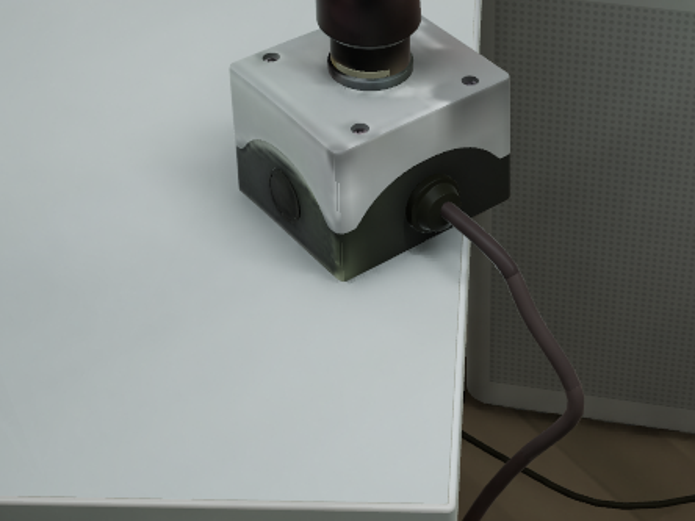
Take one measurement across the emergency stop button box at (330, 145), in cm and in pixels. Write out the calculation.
Physical size ≈ 9.9 cm
Endpoints: (258, 206), (459, 40)
Size in pixels = √((459 − 258)² + (206 − 40)²) = 261 px
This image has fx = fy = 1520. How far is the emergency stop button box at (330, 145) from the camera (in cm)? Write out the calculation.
Distance = focal length × physical size ÷ size in pixels = 1520 × 9.9 ÷ 261 = 57.7 cm
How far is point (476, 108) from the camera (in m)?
0.549
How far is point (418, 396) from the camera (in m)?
0.501
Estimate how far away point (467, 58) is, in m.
0.563
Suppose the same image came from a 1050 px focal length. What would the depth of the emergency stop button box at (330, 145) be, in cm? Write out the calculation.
Distance = focal length × physical size ÷ size in pixels = 1050 × 9.9 ÷ 261 = 39.8 cm
